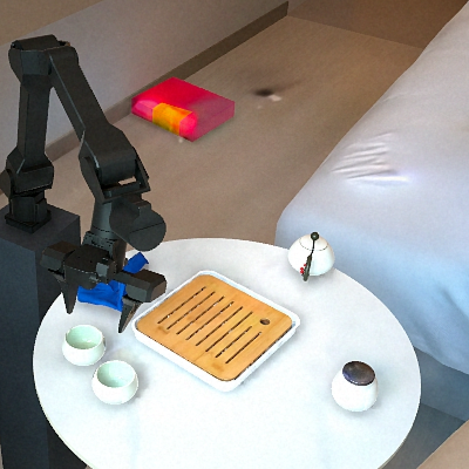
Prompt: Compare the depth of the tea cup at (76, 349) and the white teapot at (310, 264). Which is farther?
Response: I'd go with the white teapot.

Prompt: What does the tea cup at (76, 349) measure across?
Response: About 0.07 m.

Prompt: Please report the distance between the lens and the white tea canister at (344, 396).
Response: Roughly 1.18 m from the viewpoint.

